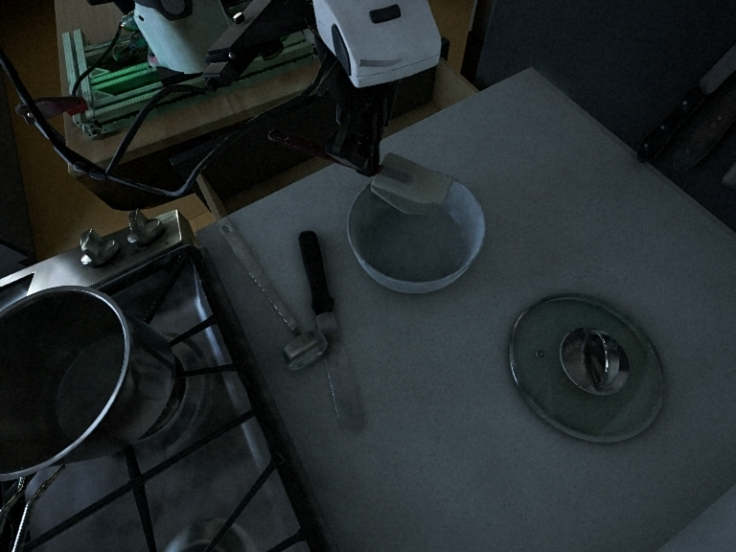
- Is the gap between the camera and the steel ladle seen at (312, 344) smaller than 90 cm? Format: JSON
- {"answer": true}
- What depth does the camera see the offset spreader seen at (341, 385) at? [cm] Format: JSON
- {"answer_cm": 43.0}
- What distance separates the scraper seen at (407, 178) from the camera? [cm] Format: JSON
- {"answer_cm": 43.0}
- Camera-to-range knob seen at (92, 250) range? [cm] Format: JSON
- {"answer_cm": 48.5}
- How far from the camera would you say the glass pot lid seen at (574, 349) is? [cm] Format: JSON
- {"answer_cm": 40.4}
